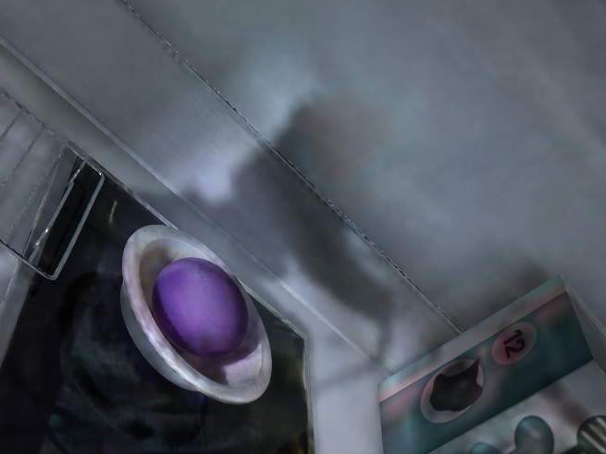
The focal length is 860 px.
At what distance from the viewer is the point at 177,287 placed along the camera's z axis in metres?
0.649

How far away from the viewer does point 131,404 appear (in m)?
0.603

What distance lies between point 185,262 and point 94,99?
0.210m

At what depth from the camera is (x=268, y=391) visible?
2.485ft

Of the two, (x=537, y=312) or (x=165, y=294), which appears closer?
(x=165, y=294)

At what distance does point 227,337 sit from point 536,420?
0.326m

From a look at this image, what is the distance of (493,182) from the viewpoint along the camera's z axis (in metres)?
0.864

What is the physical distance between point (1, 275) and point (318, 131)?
345 mm

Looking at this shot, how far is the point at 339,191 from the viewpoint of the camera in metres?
0.865

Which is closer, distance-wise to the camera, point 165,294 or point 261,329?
point 165,294

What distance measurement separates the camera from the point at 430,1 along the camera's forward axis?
75.1 centimetres

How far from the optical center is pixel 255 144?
0.817m

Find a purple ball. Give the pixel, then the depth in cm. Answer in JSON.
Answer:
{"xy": [187, 312], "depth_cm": 64.4}

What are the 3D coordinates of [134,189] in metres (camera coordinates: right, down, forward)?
(-0.151, -0.034, 0.787)

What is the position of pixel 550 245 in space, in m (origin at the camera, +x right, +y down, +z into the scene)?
(0.267, 0.020, 0.913)

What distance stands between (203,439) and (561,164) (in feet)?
1.484

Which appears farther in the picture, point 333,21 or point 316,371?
point 316,371

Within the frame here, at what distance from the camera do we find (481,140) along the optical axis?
2.738 ft
